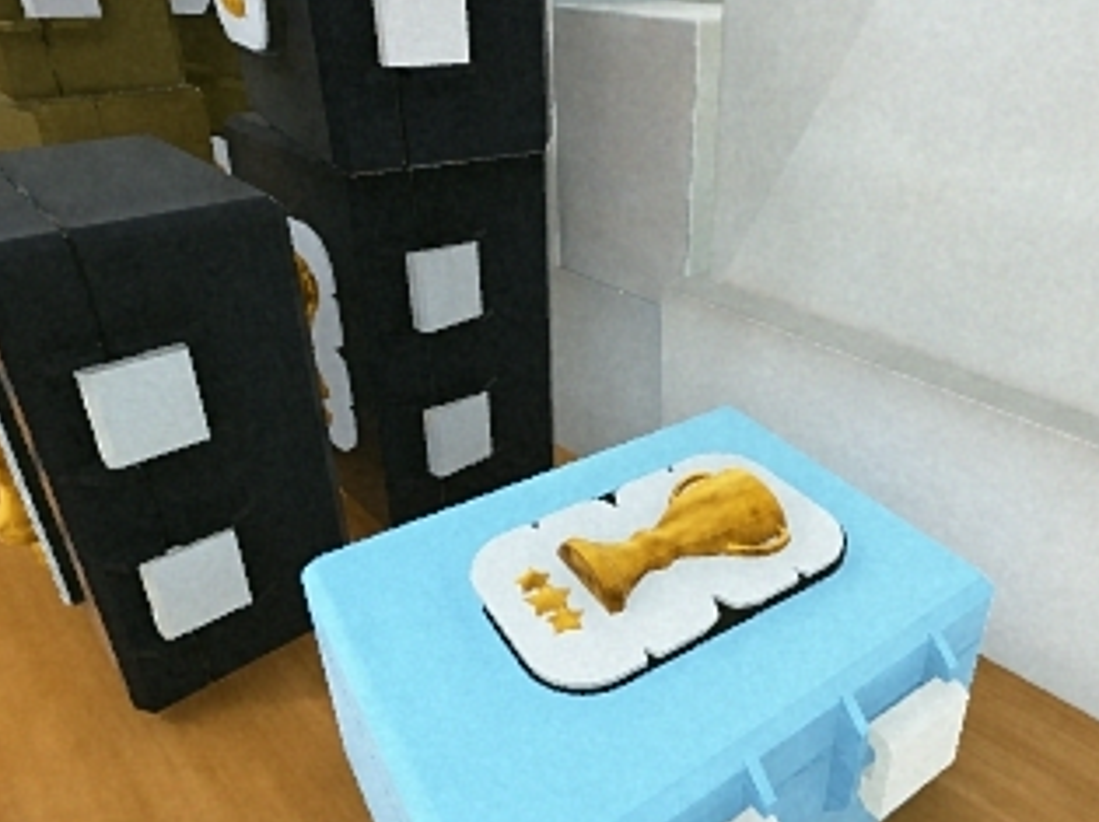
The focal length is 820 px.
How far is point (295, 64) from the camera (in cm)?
19.6
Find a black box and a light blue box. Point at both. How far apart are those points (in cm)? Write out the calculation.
Black box: at (155, 362), depth ≈ 16.5 cm
Light blue box: at (596, 732), depth ≈ 13.2 cm
Offset across the image ≈ 10.8 cm
Depth offset = 16.5 - 13.2 = 3.3 cm
Distance = √(offset across the image² + depth offset²) = √(10.8² + 3.3²) = 11.3 cm
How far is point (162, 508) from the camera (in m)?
0.18
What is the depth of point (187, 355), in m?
0.17
